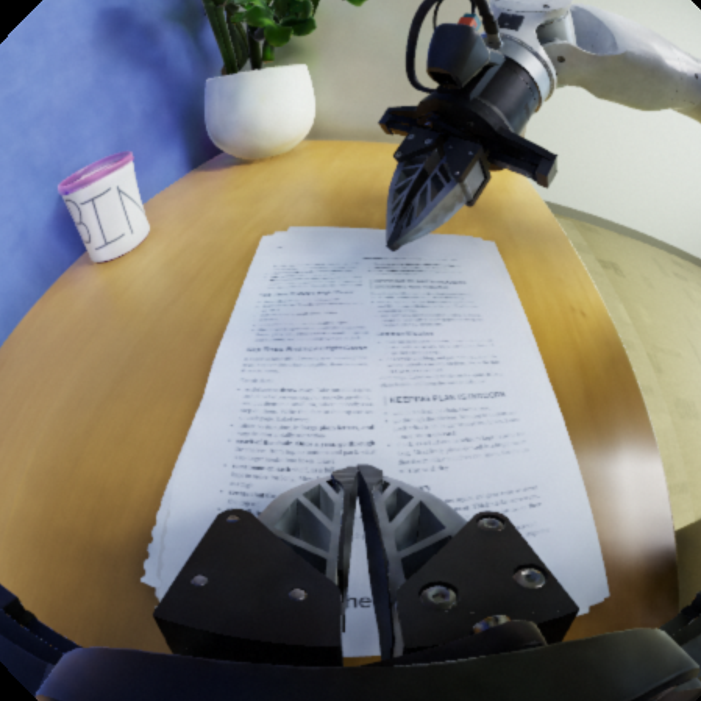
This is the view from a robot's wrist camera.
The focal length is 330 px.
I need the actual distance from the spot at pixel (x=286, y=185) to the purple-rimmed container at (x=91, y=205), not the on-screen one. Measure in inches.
Around 9.4 inches, point to point.
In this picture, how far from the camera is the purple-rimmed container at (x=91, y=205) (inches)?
I'd say 9.0 inches.
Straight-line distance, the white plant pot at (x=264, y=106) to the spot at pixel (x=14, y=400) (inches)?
Just about 18.5 inches.
